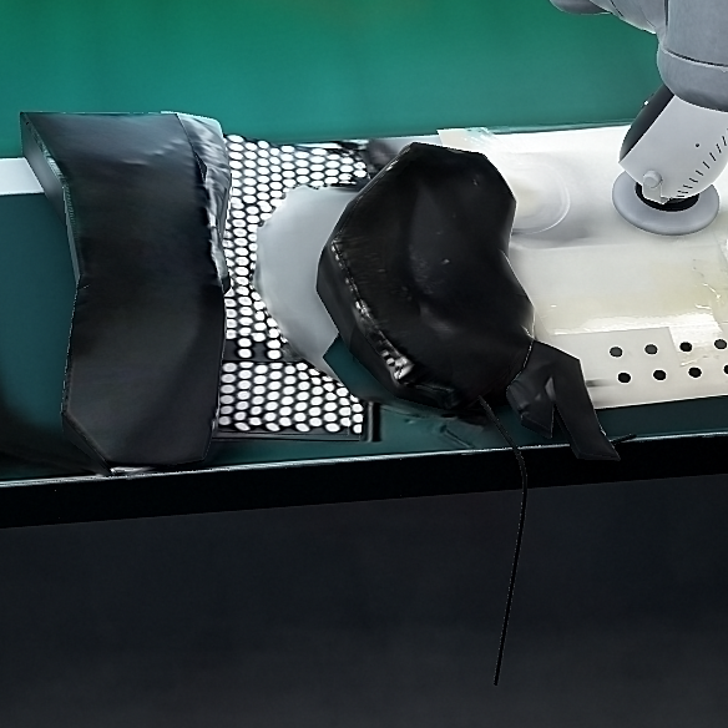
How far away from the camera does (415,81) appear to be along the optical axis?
6.158ft

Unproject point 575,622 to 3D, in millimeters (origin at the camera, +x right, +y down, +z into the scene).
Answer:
(258, 316, 2386)

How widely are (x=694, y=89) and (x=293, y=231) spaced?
655 mm

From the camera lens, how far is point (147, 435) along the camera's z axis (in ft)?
4.998

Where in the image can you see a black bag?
(453, 278)

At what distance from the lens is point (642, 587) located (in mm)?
2428

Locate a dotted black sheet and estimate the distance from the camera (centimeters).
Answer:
[306, 402], 156.9 centimeters

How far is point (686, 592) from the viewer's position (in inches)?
95.47

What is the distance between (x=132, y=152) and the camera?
1.707 m

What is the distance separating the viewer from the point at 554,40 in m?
1.932

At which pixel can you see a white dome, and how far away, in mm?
(670,196), 1707 mm

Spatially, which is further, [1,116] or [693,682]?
[693,682]

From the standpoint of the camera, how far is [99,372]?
1.541 m

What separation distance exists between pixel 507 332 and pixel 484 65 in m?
0.414

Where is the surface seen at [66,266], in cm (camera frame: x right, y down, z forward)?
(-25.0, -8.2, 167.6)

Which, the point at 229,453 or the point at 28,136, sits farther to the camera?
the point at 28,136

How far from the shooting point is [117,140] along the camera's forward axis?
171.9cm

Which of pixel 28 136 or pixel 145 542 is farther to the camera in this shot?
pixel 145 542

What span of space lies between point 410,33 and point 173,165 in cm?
34.6

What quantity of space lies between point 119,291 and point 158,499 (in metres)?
0.175
